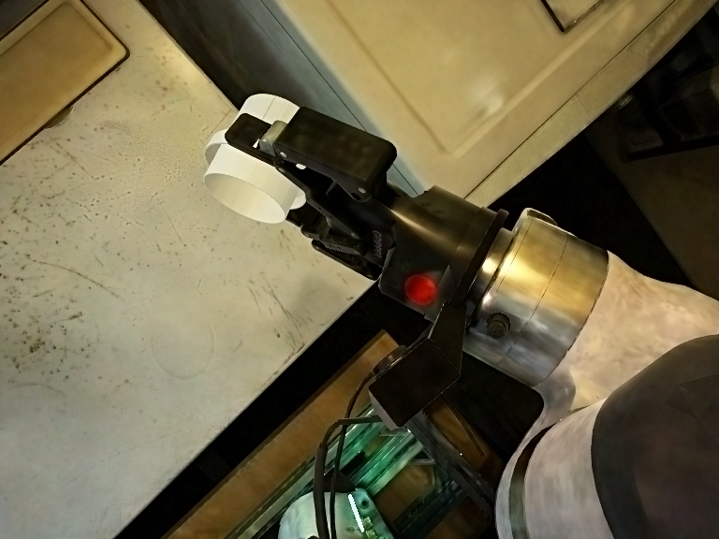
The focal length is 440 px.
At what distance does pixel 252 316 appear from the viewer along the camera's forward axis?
567mm

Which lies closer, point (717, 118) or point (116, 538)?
point (717, 118)

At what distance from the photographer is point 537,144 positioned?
542 millimetres

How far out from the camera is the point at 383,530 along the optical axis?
2.383 feet

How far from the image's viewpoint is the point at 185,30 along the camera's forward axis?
95.0 cm

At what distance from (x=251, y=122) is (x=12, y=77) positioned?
41.0 cm

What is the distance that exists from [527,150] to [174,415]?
552 mm

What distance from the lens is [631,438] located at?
0.121 metres

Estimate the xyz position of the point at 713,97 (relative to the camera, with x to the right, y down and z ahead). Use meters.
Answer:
(1.040, -0.504, 1.289)

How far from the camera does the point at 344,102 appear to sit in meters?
0.515

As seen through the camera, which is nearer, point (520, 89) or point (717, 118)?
point (520, 89)

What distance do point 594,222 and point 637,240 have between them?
0.213m

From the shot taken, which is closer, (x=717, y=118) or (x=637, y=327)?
(x=637, y=327)

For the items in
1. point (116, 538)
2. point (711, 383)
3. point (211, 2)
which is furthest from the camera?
point (116, 538)

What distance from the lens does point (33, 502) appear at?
0.528m

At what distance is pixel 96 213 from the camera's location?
51.9 cm

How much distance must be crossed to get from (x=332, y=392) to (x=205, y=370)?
26.0cm

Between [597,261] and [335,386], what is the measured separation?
59.5 cm

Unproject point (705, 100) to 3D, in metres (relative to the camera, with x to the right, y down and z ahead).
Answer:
(1.046, -0.511, 1.329)

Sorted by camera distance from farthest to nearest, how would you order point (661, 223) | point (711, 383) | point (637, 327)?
point (661, 223), point (637, 327), point (711, 383)

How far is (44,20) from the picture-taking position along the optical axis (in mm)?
486

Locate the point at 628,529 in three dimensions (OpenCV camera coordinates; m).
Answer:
(0.072, 0.069, 0.117)

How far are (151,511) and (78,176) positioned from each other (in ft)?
4.536
